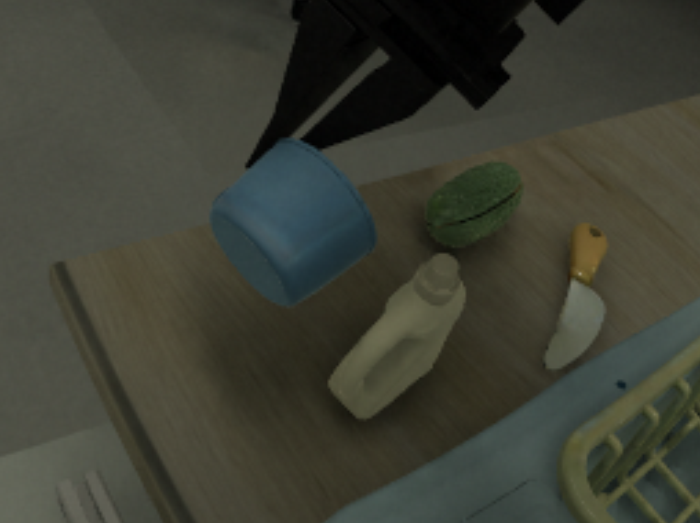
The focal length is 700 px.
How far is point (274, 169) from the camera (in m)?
0.26
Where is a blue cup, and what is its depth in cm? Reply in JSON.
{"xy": [312, 218], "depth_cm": 25.1}
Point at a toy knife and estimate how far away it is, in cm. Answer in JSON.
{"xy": [582, 257], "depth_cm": 41.9}
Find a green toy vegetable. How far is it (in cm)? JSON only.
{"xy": [458, 218], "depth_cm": 39.5}
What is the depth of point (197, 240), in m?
0.38
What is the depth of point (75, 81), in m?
1.80
